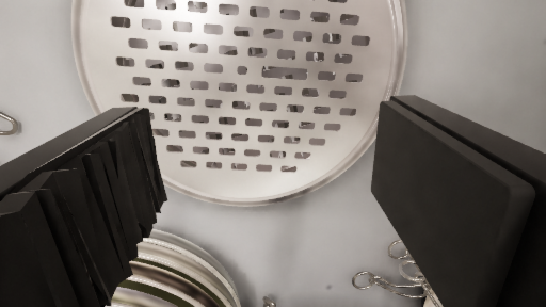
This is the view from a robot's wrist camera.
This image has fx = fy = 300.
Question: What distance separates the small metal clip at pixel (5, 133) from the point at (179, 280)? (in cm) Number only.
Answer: 11.9

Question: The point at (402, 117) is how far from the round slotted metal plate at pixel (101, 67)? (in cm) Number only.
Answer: 12.1

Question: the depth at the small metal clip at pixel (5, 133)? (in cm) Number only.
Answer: 15.7

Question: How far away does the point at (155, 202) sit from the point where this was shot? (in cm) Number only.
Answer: 7.9

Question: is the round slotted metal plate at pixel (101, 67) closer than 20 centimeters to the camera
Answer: yes

